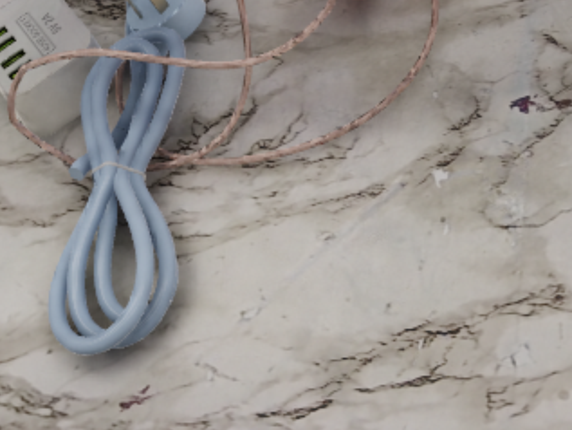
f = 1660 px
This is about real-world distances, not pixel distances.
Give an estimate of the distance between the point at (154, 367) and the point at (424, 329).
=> 11.3 cm
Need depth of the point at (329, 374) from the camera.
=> 64.5 cm
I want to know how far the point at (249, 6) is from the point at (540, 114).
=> 16.5 cm
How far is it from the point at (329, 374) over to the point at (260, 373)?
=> 2.9 cm
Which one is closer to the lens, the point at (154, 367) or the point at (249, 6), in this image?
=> the point at (154, 367)
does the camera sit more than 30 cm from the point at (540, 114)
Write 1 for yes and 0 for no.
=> 1
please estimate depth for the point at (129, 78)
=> 78.3 cm
